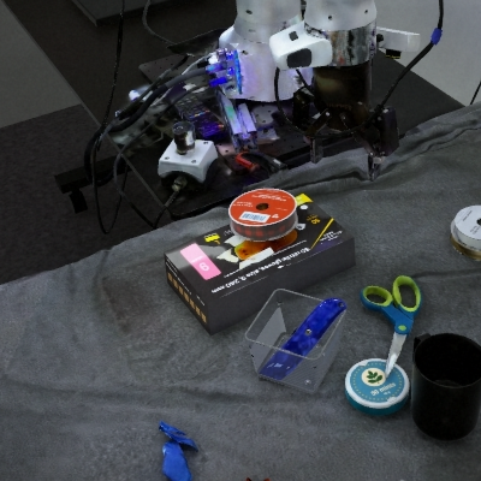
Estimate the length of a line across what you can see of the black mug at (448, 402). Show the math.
Actual size ≈ 12.4 cm
Edges: (447, 441), (451, 333)
Apparent size = sqrt((451 - 447)^2 + (441 - 333)^2) = 108 px
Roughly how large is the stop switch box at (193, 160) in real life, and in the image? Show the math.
Actual size ≈ 9.3 cm
Edges: (165, 149), (216, 170)
Apparent size = sqrt((216 - 165)^2 + (170 - 149)^2) = 55 px
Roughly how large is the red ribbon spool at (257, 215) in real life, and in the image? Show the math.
Actual size ≈ 9.9 cm
Edges: (228, 215), (297, 215)
Apparent size = 297 - 228 = 69 px
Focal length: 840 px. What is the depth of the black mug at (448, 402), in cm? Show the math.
Distance from the camera = focal length * actual size / apparent size = 840 * 12.4 / 108 = 96.4 cm
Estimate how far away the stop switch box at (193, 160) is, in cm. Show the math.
Distance from the camera = focal length * actual size / apparent size = 840 * 9.3 / 55 = 142.0 cm
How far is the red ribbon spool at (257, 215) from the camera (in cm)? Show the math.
Distance from the camera = focal length * actual size / apparent size = 840 * 9.9 / 69 = 120.5 cm
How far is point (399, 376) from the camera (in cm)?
104.2
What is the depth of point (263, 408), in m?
1.042
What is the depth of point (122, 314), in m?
1.189
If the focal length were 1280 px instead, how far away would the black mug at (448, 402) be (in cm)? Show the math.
Distance from the camera = focal length * actual size / apparent size = 1280 * 12.4 / 108 = 147.0 cm
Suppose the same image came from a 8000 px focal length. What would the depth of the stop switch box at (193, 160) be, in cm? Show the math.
Distance from the camera = focal length * actual size / apparent size = 8000 * 9.3 / 55 = 1352.7 cm
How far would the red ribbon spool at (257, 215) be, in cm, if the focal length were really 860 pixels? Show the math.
Distance from the camera = focal length * actual size / apparent size = 860 * 9.9 / 69 = 123.4 cm
